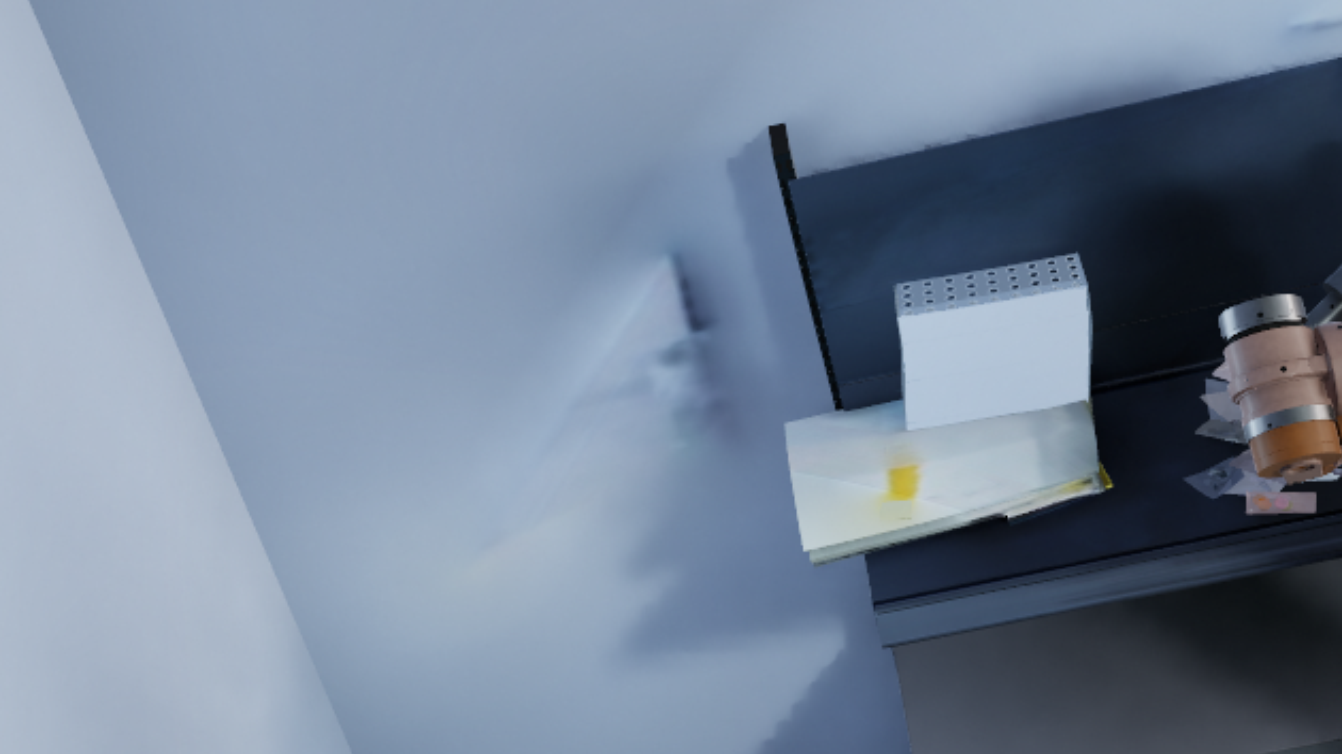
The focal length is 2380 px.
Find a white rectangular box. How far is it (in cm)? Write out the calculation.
Position in the image: (1029, 339)
Edges: (901, 356), (1092, 325)
Size in the image = sqrt((1092 - 901)**2 + (356 - 325)**2) = 193 px
True size ~ 22.1 cm
Distance from the camera = focal length * true size / size in the image = 2380 * 22.1 / 193 = 272.5 cm
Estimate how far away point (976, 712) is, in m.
2.956
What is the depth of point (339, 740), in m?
3.224
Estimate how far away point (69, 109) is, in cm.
264.6
